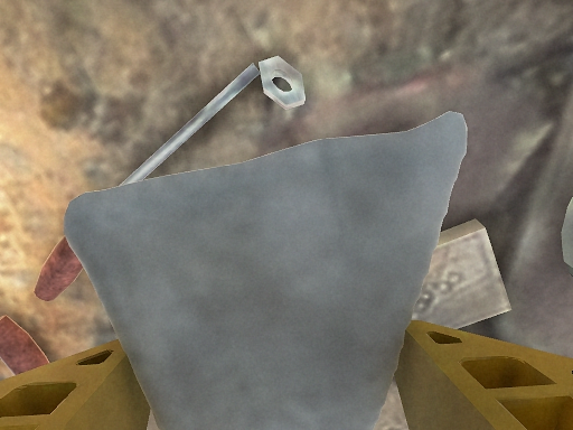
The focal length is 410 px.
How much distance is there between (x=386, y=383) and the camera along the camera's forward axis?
0.092 meters

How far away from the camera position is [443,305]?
20.4cm

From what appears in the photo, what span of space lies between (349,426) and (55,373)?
66mm

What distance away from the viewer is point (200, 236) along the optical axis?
73mm

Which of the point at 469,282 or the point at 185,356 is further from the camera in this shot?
the point at 469,282

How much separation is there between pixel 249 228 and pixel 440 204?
0.033 meters

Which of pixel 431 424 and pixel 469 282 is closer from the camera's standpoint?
pixel 431 424

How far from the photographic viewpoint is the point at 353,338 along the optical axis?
0.085m

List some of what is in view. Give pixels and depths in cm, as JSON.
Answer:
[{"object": "small metal nut", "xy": [280, 69], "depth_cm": 17.7}, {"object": "red handled screwdriver", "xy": [208, 113], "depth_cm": 18.9}]

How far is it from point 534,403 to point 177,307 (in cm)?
6.2

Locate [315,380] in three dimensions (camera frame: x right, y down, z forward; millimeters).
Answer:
(6, 37, 92)

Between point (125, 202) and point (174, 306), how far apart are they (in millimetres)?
22

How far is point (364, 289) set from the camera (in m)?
0.080

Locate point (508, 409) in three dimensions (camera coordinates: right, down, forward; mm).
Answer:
(34, 29, 62)

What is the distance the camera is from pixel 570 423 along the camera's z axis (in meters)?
0.062

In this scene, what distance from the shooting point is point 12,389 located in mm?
71

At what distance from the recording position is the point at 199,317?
0.269ft

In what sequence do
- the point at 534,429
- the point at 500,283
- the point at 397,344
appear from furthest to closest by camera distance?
the point at 500,283
the point at 397,344
the point at 534,429
